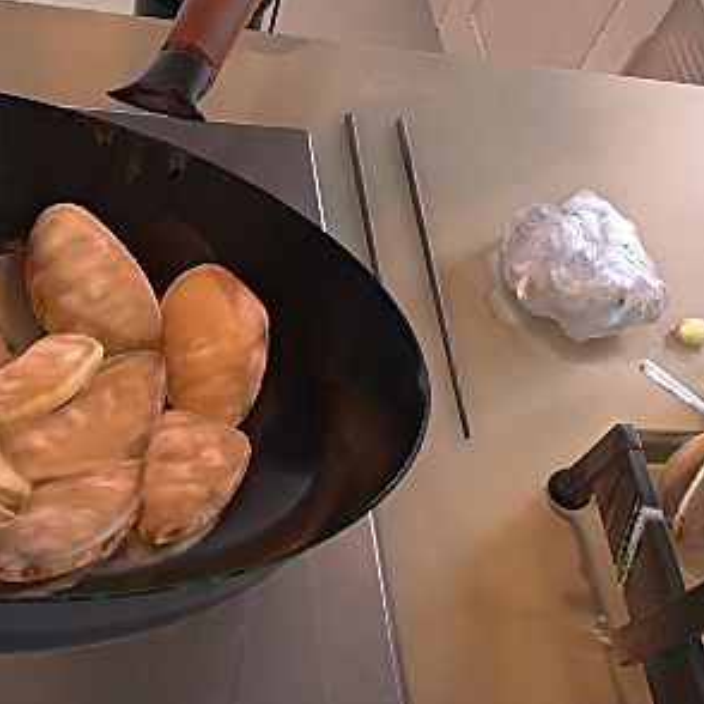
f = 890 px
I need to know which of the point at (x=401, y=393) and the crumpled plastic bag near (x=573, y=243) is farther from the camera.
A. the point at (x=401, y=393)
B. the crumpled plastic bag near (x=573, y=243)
B

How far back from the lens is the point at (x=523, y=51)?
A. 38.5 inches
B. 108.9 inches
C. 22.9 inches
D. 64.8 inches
D

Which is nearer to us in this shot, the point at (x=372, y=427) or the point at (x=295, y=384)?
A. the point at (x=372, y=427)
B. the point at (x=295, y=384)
A

